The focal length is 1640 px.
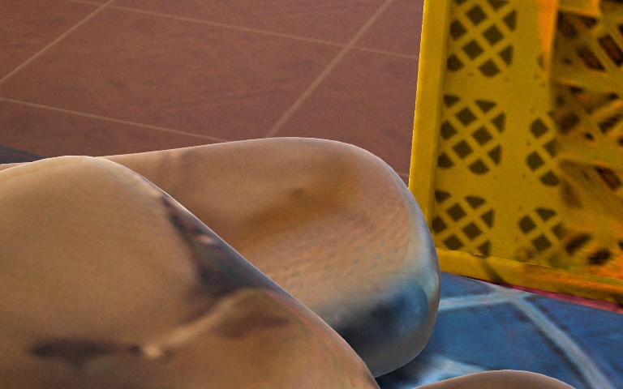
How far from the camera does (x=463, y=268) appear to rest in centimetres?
132.7

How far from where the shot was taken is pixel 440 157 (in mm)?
1294

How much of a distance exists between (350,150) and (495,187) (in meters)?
0.880

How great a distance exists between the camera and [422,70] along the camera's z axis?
1.263 meters

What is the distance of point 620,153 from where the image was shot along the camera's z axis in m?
1.251

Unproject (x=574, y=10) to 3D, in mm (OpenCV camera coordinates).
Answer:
(194, -136, 1213)

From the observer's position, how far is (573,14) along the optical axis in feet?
3.984

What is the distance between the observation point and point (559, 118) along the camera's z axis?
125.3 centimetres

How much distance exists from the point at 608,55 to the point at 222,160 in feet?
2.785

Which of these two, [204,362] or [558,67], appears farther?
[558,67]

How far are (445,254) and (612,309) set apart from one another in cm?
13.9

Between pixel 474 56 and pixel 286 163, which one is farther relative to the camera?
pixel 474 56

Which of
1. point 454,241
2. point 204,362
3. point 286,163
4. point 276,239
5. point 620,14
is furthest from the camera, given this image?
point 454,241

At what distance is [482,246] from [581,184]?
0.325ft

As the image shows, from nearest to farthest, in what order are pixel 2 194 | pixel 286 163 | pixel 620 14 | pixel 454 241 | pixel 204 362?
1. pixel 204 362
2. pixel 2 194
3. pixel 286 163
4. pixel 620 14
5. pixel 454 241

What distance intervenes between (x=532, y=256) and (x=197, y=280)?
102.9cm

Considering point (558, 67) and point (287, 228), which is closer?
point (287, 228)

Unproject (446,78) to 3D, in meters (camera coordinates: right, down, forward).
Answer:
(0.104, -0.090, 1.264)

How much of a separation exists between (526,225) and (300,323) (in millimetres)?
1021

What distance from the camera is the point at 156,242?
0.305 m

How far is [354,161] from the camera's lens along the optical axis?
41.4 centimetres

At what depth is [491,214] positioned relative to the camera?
1303 mm

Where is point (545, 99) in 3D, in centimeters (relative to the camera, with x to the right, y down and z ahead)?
(17.8, -7.3, 124.9)
